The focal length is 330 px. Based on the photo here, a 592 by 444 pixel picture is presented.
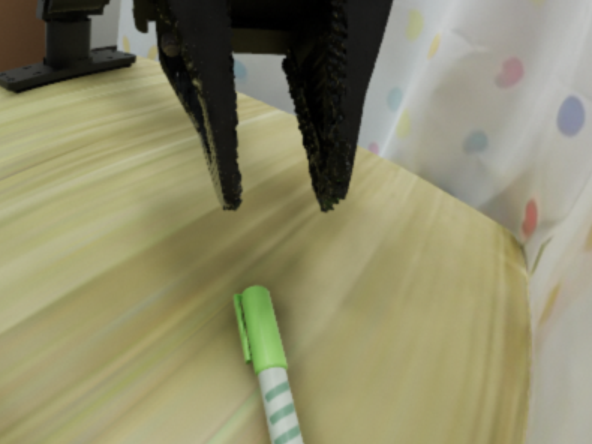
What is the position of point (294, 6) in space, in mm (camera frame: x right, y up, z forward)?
(2, 87, 117)

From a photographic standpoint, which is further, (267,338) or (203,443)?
(267,338)

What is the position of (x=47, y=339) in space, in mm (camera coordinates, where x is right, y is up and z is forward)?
(-95, -48, 99)

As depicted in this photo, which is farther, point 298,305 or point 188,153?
point 188,153

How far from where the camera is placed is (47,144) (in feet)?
0.650

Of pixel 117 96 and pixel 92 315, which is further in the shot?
pixel 117 96

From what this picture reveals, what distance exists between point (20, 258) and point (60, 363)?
6.3 centimetres

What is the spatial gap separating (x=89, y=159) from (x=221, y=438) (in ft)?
0.647

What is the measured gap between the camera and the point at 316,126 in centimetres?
11.8

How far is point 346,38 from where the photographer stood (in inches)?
3.56

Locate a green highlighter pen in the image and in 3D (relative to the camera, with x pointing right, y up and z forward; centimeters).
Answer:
(278, 407), at (-0.4, -6.3, 10.2)

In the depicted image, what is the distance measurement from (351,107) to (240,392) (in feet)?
0.348

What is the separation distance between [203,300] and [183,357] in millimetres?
30

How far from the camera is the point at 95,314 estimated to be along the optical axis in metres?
0.116

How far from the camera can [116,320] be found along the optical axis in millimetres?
118

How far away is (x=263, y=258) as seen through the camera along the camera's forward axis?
0.173m

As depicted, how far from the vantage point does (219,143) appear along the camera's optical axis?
3.44 inches

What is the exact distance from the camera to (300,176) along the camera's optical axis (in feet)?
0.837
